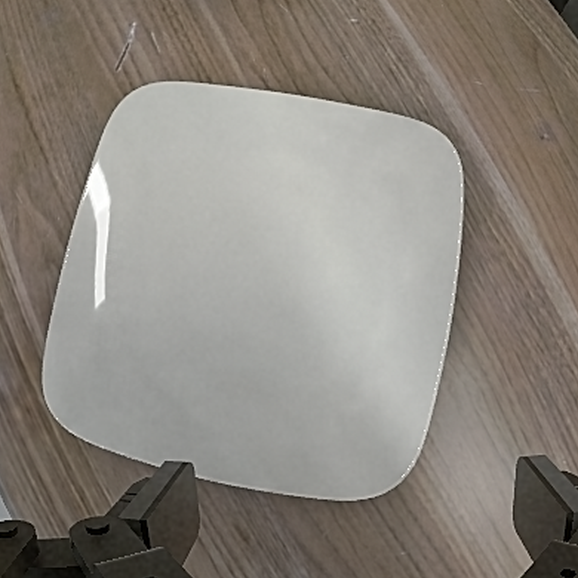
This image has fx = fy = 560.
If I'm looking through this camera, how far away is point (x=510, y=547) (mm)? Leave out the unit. 271
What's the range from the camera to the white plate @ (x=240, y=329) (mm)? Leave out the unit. 296
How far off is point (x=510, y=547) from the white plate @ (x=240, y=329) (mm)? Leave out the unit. 191
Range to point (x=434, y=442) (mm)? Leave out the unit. 284
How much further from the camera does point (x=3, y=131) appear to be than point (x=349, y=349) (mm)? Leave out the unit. 46
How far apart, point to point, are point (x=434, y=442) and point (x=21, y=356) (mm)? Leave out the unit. 241
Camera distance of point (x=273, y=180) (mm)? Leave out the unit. 308
